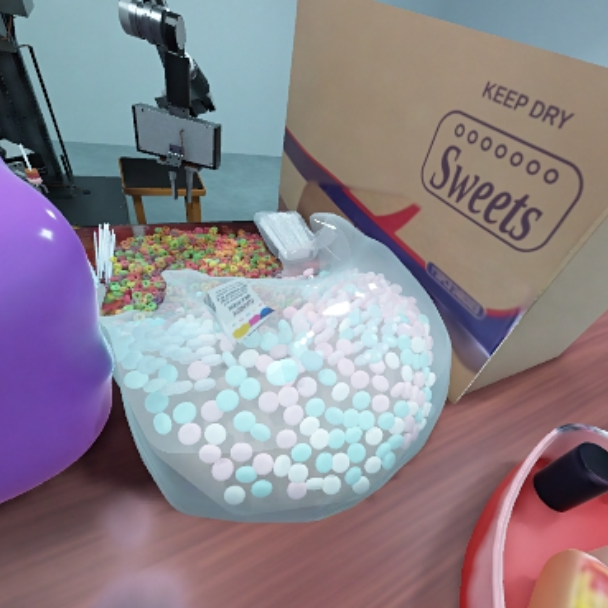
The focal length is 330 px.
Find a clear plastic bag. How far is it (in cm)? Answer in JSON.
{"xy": [323, 411], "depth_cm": 36.4}
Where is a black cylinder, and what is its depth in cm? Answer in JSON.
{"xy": [600, 470], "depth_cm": 46.6}
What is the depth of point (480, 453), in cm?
57.4
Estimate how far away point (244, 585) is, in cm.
37.5
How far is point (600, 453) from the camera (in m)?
0.49
